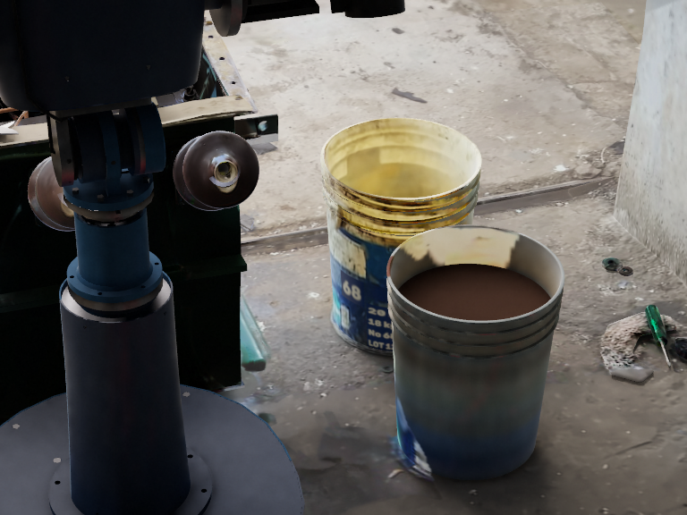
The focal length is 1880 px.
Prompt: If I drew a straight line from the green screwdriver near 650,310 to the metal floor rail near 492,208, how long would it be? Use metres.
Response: 0.5m.

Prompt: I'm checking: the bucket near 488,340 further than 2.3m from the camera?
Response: Yes.

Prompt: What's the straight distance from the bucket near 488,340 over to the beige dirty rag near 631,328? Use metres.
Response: 0.6m.

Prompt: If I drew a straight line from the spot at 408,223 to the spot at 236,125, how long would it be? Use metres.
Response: 0.4m.

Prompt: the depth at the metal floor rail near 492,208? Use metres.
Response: 4.1m.

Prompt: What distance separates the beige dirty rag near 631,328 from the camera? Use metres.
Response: 3.7m.

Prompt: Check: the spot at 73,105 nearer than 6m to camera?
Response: Yes.

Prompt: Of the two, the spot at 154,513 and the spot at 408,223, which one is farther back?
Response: The spot at 408,223.

